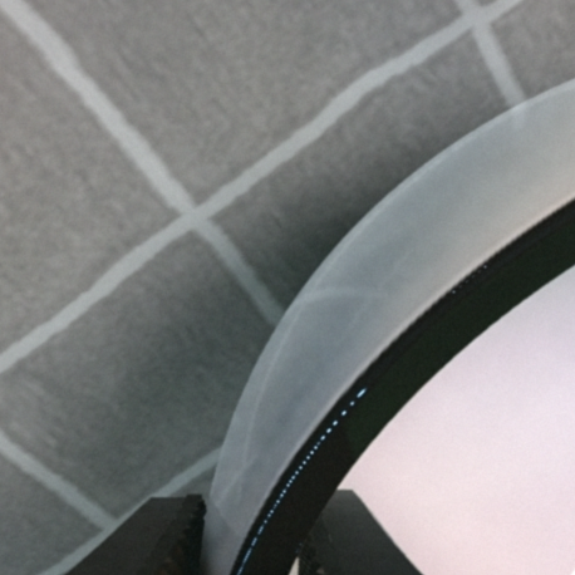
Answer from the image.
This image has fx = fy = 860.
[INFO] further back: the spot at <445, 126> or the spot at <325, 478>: the spot at <445, 126>
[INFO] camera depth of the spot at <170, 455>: 14 cm
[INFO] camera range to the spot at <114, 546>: 8 cm
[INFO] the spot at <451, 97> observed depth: 12 cm
